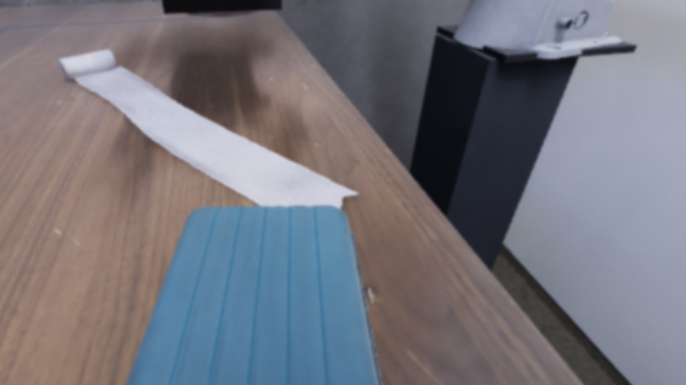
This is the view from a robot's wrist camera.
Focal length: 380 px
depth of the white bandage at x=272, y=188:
9.6 inches
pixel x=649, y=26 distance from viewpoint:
35.4 inches
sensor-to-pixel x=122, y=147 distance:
10.9 inches
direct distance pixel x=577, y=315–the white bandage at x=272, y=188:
48.2 inches
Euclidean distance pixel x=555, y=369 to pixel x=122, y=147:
11.9 inches
